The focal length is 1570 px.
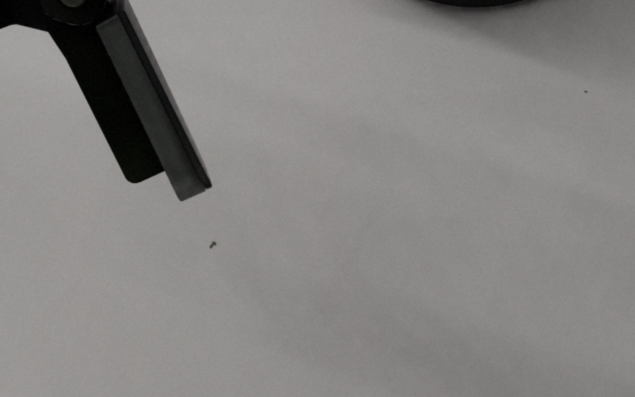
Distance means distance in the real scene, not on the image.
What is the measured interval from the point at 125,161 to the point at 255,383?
0.569 feet

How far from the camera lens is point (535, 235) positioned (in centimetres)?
47.0

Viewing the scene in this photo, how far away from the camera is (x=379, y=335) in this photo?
1.490ft

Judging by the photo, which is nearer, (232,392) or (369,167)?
(232,392)

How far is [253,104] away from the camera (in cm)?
51.0

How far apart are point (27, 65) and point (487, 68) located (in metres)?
0.155

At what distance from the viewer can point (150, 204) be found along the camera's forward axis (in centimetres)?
49.0

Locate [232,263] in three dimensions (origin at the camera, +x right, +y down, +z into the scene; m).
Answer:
(-0.026, 0.020, 0.474)

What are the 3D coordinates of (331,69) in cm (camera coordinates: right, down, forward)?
(0.5, -4.2, 51.6)

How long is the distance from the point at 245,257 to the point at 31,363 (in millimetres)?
71

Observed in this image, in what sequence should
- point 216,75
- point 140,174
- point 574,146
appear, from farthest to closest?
1. point 216,75
2. point 574,146
3. point 140,174

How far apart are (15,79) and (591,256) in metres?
0.201

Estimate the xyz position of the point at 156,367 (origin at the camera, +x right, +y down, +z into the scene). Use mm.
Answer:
(-47, 49, 455)

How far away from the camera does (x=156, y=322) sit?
464mm

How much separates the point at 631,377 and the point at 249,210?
0.127m

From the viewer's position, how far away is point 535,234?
1.542 ft

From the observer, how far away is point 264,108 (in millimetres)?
509

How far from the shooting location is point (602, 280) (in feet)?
1.503

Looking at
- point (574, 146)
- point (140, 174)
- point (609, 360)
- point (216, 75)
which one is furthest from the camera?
point (216, 75)

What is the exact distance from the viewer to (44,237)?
48.7 centimetres

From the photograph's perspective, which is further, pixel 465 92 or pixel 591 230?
pixel 465 92

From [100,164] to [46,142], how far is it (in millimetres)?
21

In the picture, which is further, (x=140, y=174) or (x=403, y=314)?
(x=403, y=314)
